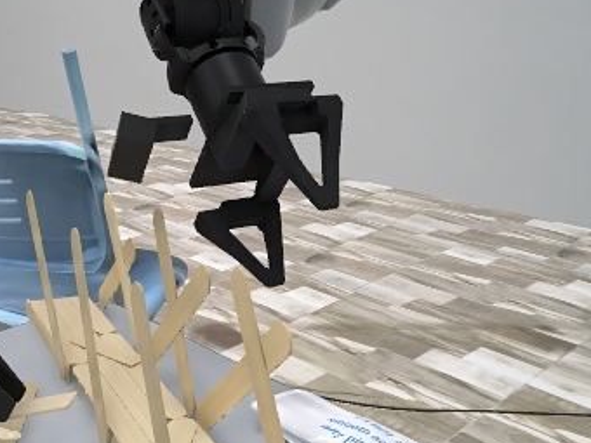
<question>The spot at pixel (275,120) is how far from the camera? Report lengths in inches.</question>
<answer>19.5</answer>
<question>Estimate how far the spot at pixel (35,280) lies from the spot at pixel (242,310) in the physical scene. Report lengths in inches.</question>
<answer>46.0</answer>
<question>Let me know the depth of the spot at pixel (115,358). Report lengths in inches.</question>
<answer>22.6</answer>
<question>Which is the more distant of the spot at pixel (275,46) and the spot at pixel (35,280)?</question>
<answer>spot at pixel (35,280)</answer>
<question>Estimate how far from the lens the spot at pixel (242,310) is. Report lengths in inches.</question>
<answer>17.0</answer>
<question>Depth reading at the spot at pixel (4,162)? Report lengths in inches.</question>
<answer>44.2</answer>
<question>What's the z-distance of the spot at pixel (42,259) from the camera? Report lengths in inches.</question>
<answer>22.9</answer>
